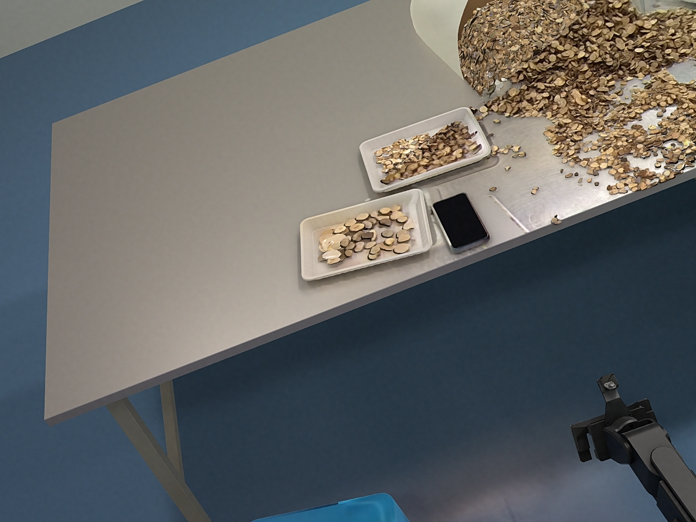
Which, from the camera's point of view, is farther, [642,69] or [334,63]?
[334,63]

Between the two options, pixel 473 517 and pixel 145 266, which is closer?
pixel 145 266

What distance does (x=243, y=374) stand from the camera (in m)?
2.889

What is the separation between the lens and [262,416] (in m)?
2.740

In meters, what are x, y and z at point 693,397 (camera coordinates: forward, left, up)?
(2.375, -0.861, -0.341)

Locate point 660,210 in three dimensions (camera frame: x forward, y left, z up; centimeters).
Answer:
(289.5, -95.0, 15.5)

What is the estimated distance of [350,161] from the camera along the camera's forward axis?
221.1 cm

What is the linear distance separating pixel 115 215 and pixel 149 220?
112 mm

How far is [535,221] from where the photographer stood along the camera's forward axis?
6.165 feet

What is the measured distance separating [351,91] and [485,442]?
3.172 ft

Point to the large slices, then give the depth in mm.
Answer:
[335,250], 1964 mm

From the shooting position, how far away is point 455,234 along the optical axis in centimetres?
190.3

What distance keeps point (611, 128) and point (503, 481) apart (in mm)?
907

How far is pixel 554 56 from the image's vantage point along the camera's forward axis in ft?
7.168

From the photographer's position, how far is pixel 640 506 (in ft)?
7.219

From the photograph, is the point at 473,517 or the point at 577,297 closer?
the point at 473,517

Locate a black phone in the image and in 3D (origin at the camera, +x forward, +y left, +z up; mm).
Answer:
[462, 226], at (1914, -230, 69)

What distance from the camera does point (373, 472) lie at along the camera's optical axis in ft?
8.154

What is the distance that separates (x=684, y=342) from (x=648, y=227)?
47.1 cm
